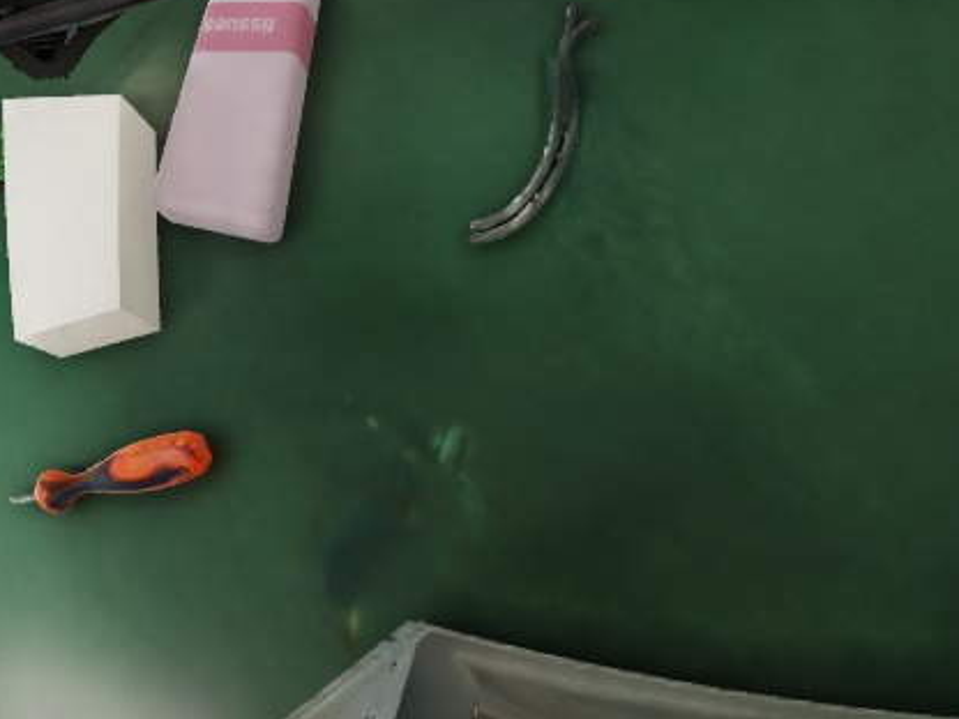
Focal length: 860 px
check: width of the white box near (56, 296) < 40 mm? Yes or no?
Answer: no
how long the white box near (56, 296) in real life
I need it in mm. Just the number.
Answer: 120
How much distance separates the camera from the white box near (56, 296)? I need it in mm. Just the number.
Answer: 360
